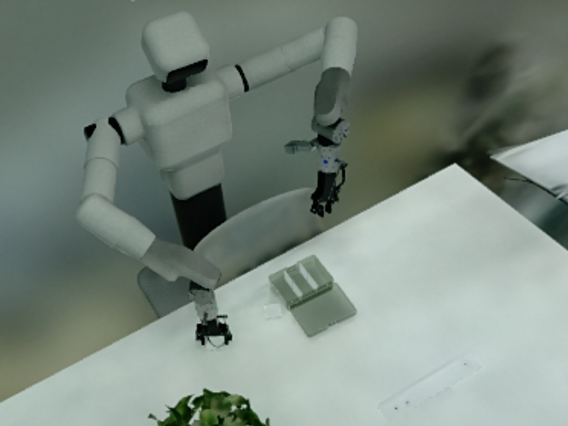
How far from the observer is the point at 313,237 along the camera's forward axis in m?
2.272

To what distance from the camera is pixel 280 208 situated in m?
2.182

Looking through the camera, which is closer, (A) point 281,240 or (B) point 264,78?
(B) point 264,78

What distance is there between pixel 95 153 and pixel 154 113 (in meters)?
0.200

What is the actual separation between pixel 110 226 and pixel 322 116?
580 mm

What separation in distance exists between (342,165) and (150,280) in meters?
1.212

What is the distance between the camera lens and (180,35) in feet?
5.926

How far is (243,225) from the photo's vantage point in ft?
7.030

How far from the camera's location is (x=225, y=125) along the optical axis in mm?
2059

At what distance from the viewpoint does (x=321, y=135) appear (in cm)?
182.3

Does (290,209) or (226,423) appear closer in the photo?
(226,423)

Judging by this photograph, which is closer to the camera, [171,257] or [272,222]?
[171,257]

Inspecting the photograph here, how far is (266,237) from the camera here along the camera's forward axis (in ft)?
7.216

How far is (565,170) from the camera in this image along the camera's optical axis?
2.221 m

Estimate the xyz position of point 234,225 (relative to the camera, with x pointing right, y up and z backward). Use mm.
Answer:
(-148, -36, -2124)

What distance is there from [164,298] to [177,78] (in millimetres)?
1102

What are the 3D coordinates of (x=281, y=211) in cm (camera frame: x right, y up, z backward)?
(-0.9, 0.5, -218.8)
